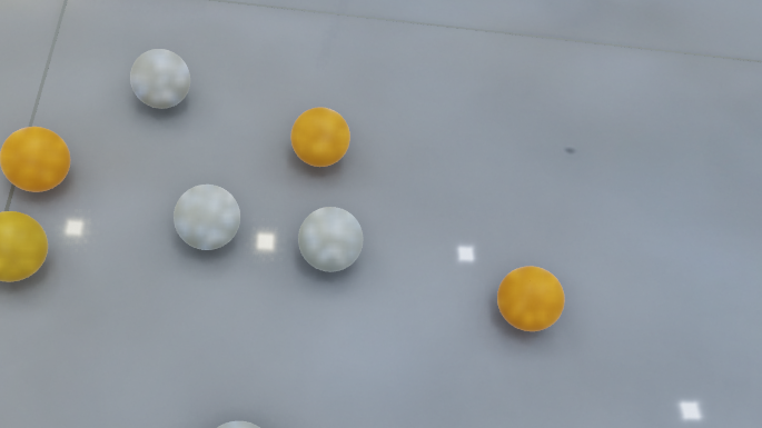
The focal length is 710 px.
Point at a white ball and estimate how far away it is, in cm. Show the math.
Location: (200, 218)
Endpoints: (173, 217), (240, 217)
Size in pixels = 240 - 173 = 67 px
True size ≈ 4.0 cm
Depth = focal length · true size / size in pixels = 710 · 4.0 / 67 = 42.4 cm
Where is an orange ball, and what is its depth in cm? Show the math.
Location: (42, 163)
Endpoints: (35, 126), (35, 192)
Size in pixels = 192 - 126 = 66 px
True size ≈ 4.0 cm
Depth = focal length · true size / size in pixels = 710 · 4.0 / 66 = 43.0 cm
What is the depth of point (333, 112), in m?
0.475
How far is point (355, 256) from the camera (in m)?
0.434
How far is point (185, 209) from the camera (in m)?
0.420
